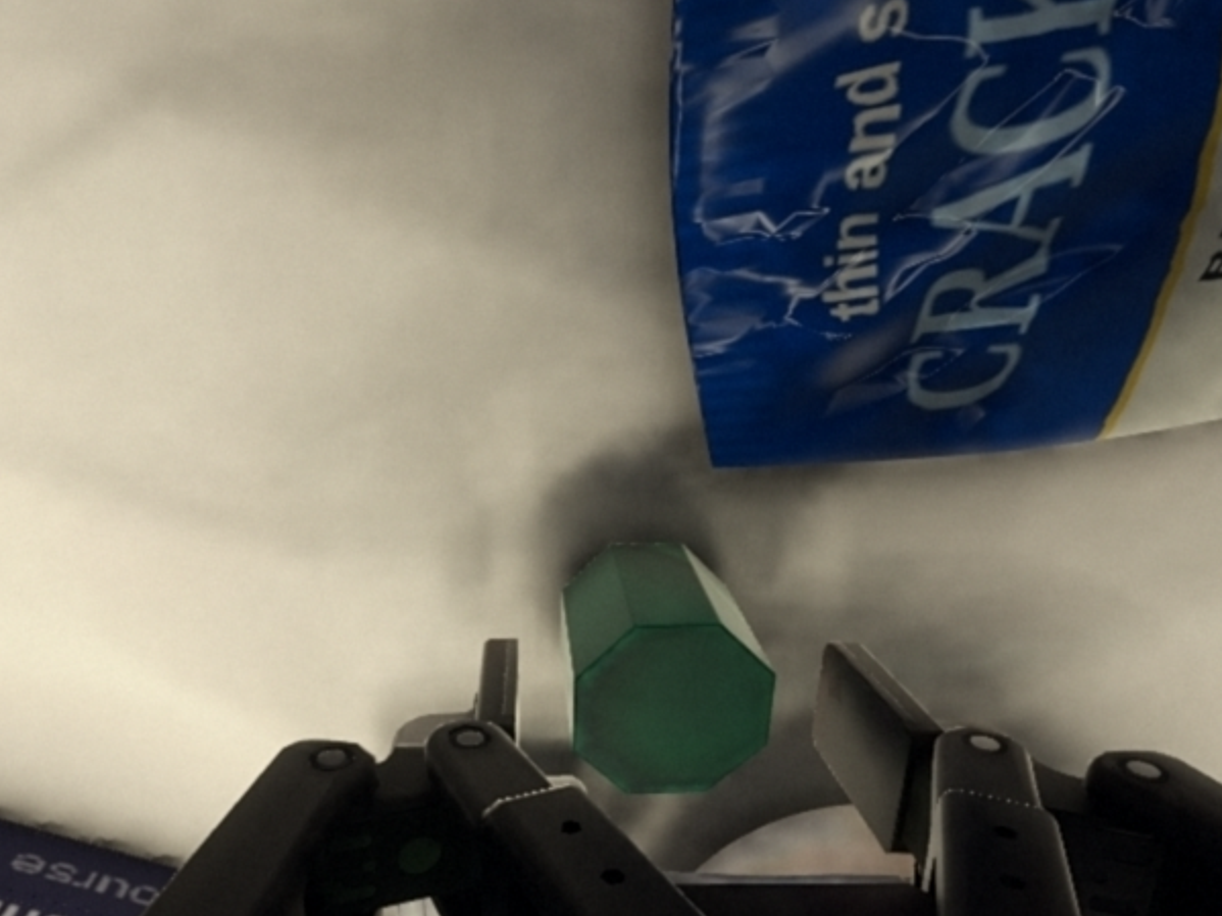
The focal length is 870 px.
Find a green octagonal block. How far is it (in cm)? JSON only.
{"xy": [702, 682], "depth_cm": 15.9}
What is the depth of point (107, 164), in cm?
15.9
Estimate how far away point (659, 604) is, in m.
0.16
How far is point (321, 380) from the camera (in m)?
0.17
